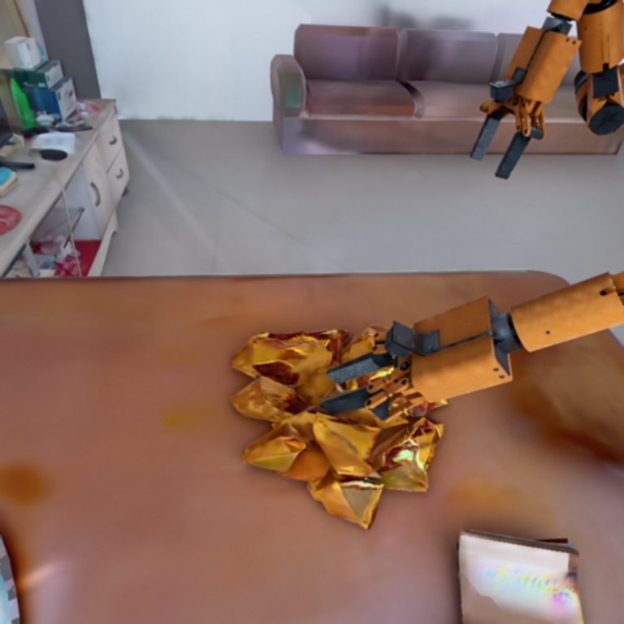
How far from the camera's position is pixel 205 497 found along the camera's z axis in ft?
1.668

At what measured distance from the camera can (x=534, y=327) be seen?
410 millimetres

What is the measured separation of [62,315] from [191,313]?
190mm

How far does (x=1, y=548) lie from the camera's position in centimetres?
44.7

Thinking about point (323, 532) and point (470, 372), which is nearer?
point (470, 372)

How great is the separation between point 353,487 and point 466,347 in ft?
0.611

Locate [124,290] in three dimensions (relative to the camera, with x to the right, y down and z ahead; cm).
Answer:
(-30.7, -3.5, 79.1)

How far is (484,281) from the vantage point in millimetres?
876

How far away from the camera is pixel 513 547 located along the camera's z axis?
441 mm

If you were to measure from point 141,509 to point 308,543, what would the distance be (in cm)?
17.4

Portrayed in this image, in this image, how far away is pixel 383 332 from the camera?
0.539 m

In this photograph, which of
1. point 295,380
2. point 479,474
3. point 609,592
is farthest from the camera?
point 295,380

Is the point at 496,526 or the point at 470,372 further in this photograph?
the point at 496,526

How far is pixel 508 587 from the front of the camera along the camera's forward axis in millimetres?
436

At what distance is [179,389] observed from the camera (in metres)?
0.626

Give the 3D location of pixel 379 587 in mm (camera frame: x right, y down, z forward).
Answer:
(63, 255, 448)

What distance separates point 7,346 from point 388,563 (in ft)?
1.876

